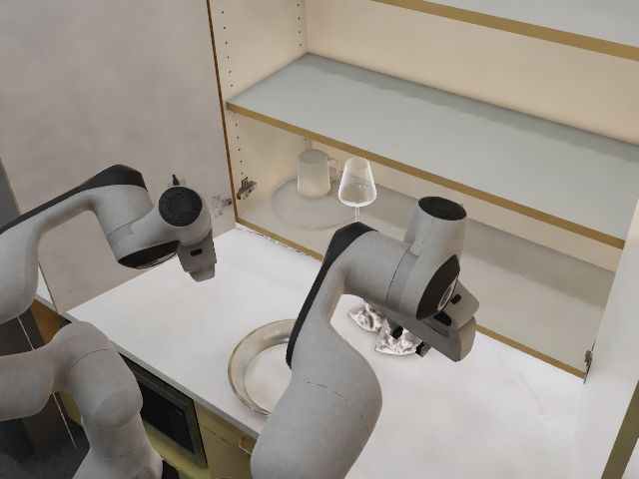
Input: Need depth of the point at column 371, row 101 from the camera. (Unit: cm) Return JSON.
Output: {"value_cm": 150}
Input: Which one is closer to the lens, the point at column 26, row 394 or the wine glass at pixel column 361, row 195, in this image? Return JSON.
Output: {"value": "point at column 26, row 394"}
Input: What's the distance from my viewpoint to the white mug at pixel column 312, row 181, in cm? Return JSON.
Output: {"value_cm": 170}
